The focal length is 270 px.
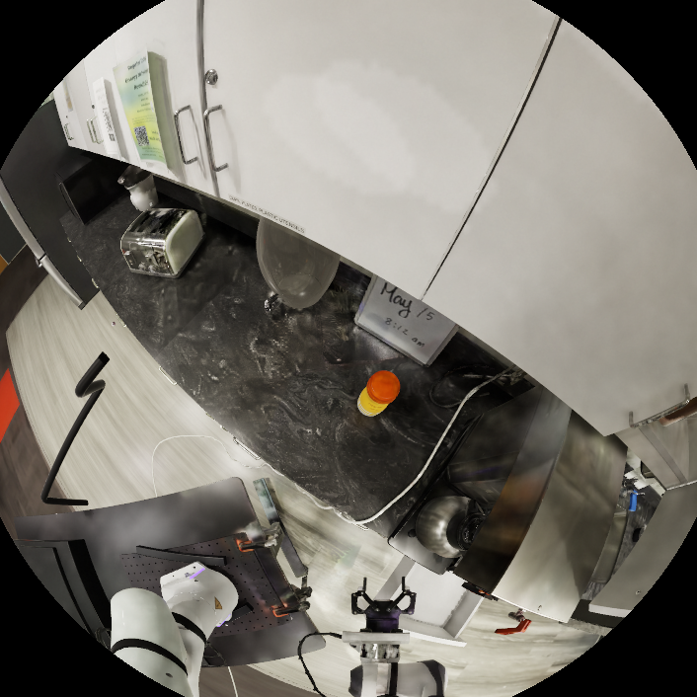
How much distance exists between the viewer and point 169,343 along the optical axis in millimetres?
728

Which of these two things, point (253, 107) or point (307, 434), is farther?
point (307, 434)

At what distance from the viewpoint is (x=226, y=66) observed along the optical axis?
174 mm

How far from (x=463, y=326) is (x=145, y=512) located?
911 mm

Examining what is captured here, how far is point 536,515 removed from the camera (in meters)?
0.24

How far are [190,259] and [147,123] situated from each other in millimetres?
620

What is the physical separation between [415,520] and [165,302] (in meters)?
1.05

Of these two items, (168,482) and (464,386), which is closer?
(464,386)

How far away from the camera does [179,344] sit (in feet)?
2.40

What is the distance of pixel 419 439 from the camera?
0.71m

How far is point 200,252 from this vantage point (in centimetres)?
91.4

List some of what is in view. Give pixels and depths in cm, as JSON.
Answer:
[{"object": "steel coffee carafe", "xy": [431, 519], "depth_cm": 51.8}, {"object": "toaster", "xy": [168, 246], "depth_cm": 72.7}]

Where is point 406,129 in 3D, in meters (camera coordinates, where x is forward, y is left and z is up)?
(0.179, -0.051, 0.194)

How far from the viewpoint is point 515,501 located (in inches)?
11.75

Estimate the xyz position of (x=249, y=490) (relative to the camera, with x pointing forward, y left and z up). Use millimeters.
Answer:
(1289, 554, -795)

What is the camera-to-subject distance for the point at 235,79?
189mm

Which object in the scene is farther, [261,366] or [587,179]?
[261,366]

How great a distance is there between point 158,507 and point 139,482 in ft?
3.40
